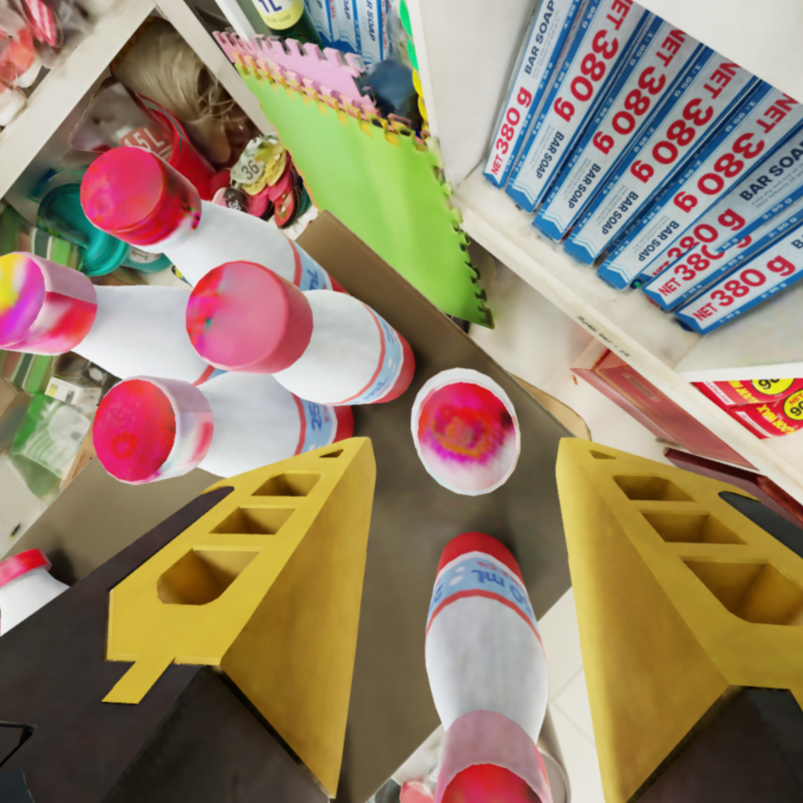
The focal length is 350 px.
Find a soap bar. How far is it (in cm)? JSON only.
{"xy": [732, 163], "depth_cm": 41.6}
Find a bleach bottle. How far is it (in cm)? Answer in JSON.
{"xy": [462, 460], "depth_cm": 8.6}
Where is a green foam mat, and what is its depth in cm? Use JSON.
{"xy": [360, 173], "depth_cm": 73.4}
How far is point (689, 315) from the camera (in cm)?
59.5
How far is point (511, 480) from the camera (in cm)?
20.5
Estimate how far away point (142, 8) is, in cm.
80.8
